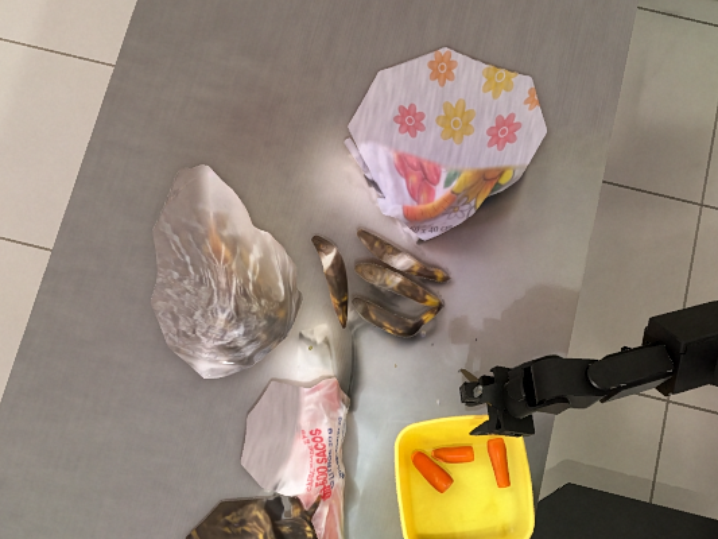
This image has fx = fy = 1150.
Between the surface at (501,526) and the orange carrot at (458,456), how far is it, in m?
0.13 metres
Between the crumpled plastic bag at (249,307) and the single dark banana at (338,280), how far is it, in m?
0.16 metres
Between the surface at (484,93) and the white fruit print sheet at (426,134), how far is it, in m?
0.13 metres
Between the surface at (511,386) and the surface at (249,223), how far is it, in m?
0.56 metres
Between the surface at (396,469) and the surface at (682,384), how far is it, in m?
0.45 metres
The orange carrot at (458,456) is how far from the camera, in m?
1.86 metres
